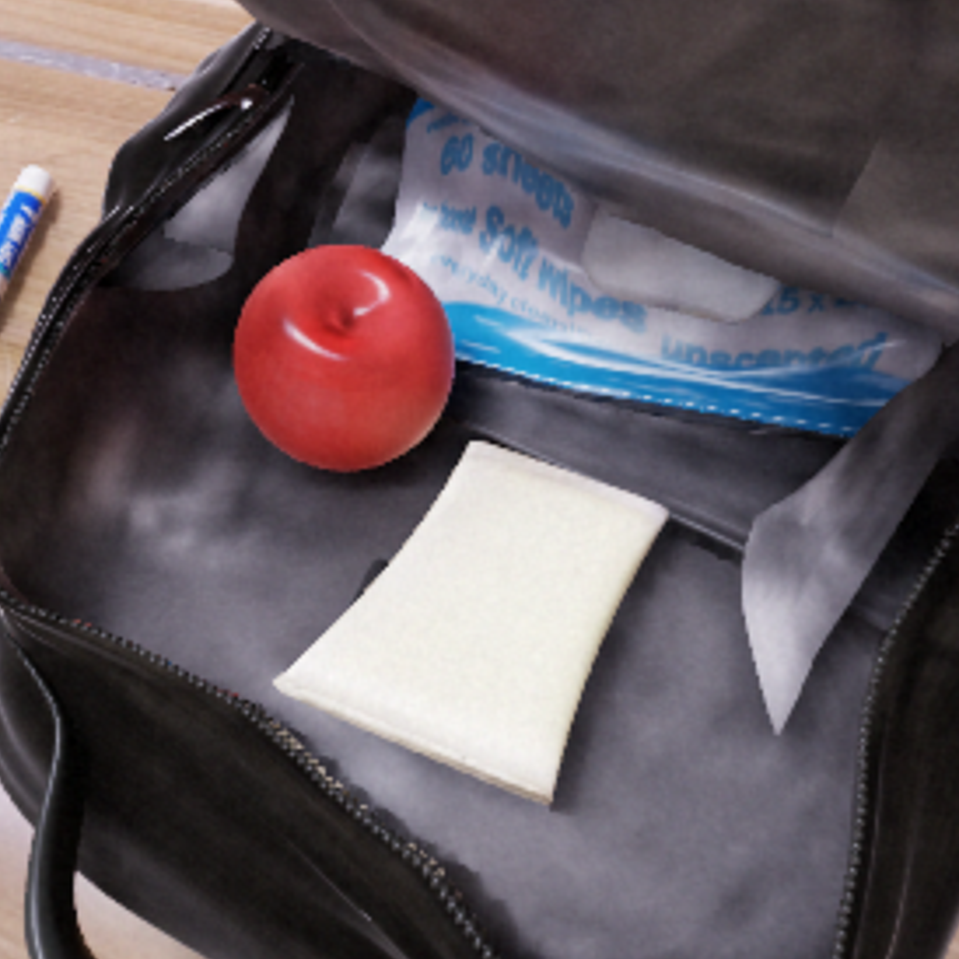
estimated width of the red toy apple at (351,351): 7.2 cm
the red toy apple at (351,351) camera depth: 23.0 cm
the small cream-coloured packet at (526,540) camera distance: 23.3 cm
